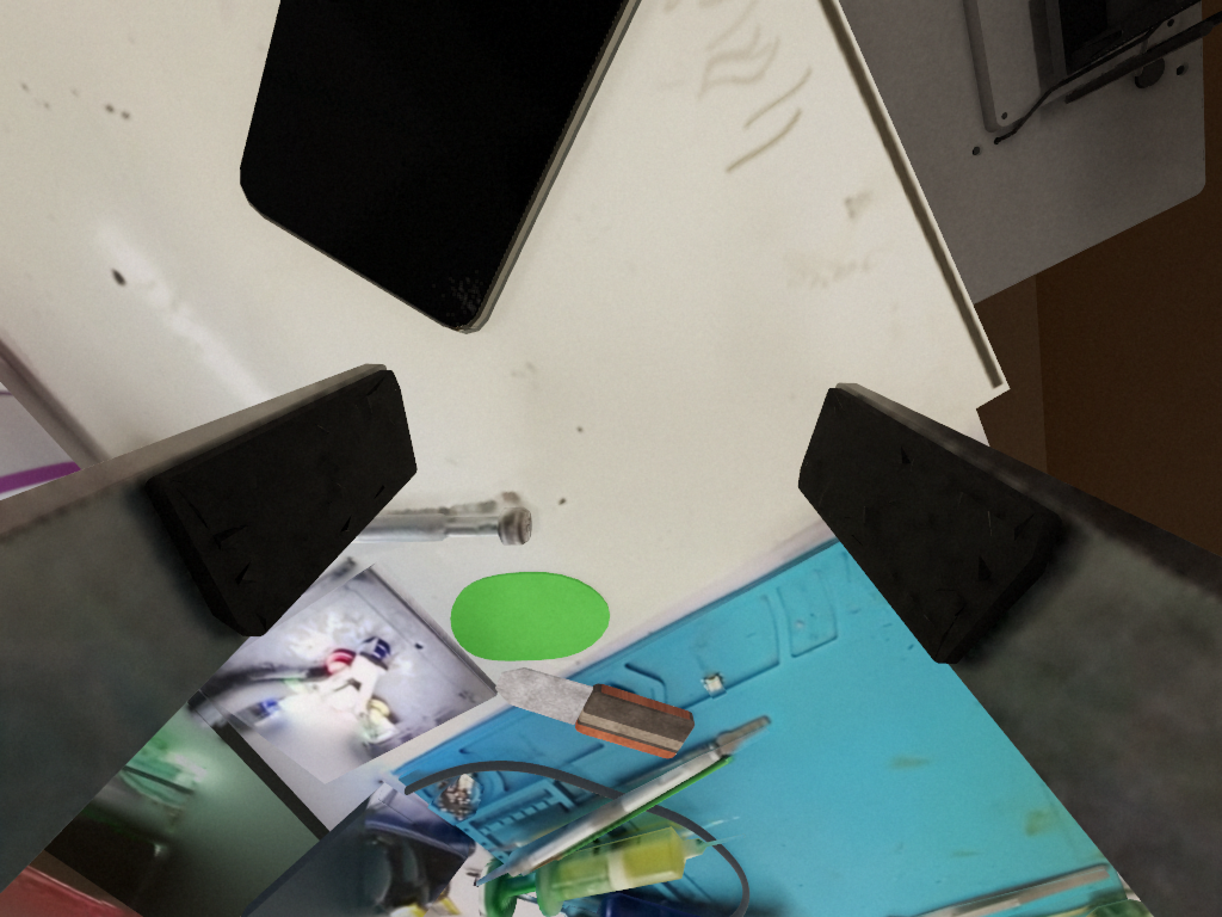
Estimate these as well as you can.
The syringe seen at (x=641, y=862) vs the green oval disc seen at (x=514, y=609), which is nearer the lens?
the green oval disc
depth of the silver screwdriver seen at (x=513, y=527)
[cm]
~14.2 cm
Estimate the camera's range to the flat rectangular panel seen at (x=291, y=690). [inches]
~7.1 in
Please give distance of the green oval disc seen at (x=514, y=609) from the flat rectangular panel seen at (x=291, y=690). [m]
~0.121 m
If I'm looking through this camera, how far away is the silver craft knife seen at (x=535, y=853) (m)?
~0.202 m
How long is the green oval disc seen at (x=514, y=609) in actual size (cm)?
~7.2 cm
